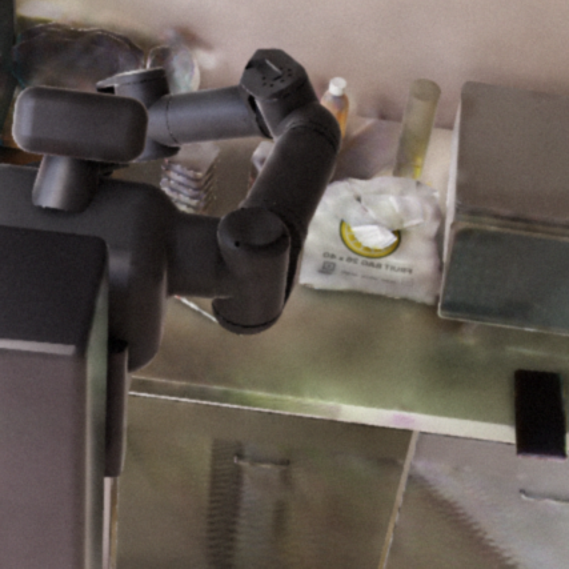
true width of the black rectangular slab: 0.08 m
